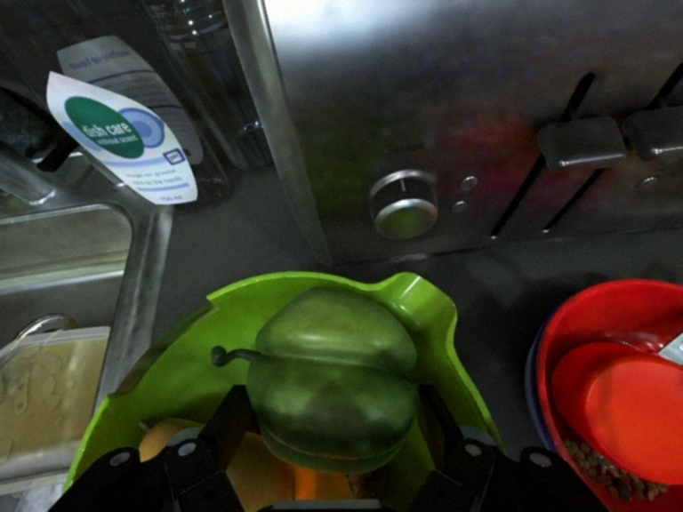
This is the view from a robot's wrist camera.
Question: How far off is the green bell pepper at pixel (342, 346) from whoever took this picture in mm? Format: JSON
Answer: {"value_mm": 118}

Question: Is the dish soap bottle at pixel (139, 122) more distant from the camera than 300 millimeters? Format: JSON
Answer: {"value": false}

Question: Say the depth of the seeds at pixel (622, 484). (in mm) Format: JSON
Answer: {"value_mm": 154}

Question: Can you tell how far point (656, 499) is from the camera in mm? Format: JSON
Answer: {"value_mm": 154}

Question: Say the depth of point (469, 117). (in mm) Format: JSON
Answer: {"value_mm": 111}

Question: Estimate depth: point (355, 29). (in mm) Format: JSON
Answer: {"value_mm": 88}

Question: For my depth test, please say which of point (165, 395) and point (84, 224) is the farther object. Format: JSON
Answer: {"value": "point (84, 224)"}

